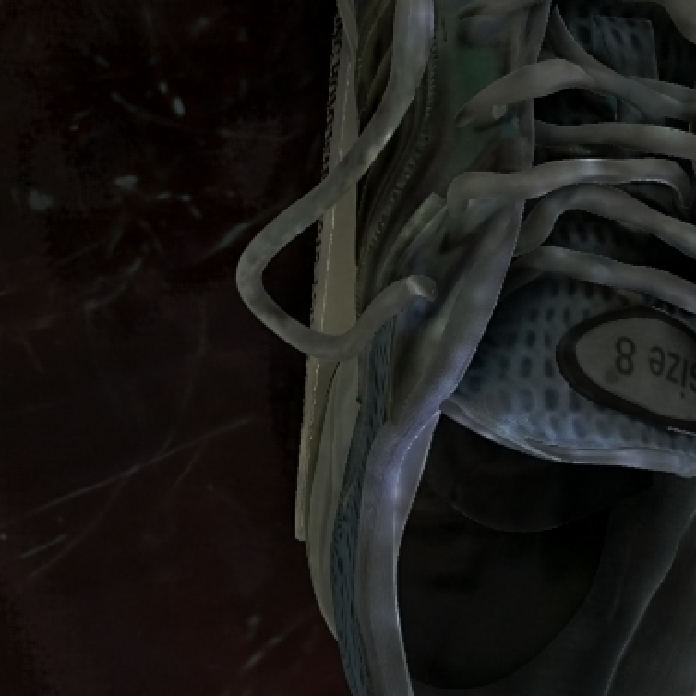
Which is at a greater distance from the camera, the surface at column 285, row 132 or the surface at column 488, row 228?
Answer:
surface at column 285, row 132
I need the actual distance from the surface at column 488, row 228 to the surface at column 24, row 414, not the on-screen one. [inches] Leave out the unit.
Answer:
6.3
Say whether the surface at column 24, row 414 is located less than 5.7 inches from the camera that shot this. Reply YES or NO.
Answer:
NO.
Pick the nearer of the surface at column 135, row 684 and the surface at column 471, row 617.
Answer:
surface at column 471, row 617
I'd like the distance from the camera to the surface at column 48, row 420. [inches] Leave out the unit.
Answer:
9.7
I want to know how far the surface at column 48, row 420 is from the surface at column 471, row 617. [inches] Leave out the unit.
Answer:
4.9
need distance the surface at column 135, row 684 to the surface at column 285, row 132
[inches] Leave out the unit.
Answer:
6.6
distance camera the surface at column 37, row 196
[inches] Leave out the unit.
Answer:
9.2
